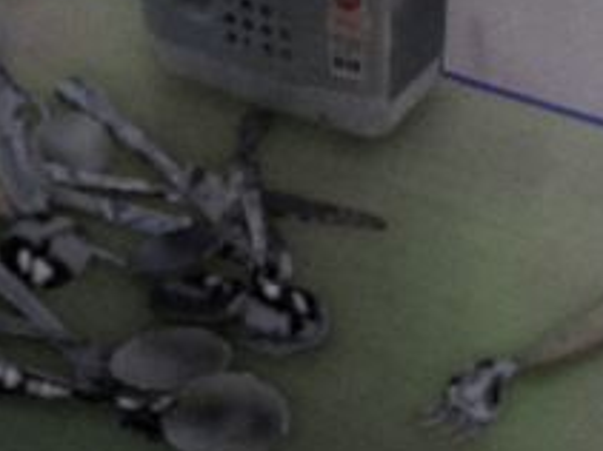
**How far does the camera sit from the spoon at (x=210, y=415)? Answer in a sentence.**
The depth at the spoon at (x=210, y=415) is 18.4 in.

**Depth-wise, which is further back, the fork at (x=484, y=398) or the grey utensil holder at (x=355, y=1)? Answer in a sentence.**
Of the fork at (x=484, y=398) and the grey utensil holder at (x=355, y=1), the more distant from the viewpoint is the grey utensil holder.

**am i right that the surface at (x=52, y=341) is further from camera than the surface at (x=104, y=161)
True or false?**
false

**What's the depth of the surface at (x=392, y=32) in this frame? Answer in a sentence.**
Along the camera's viewing axis, the surface at (x=392, y=32) is 22.7 in out.

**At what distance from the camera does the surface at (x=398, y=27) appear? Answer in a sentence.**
The camera sees the surface at (x=398, y=27) at a depth of 22.8 in.

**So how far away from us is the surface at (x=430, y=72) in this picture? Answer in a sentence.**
Measured from the camera, the surface at (x=430, y=72) is 25.4 in away.

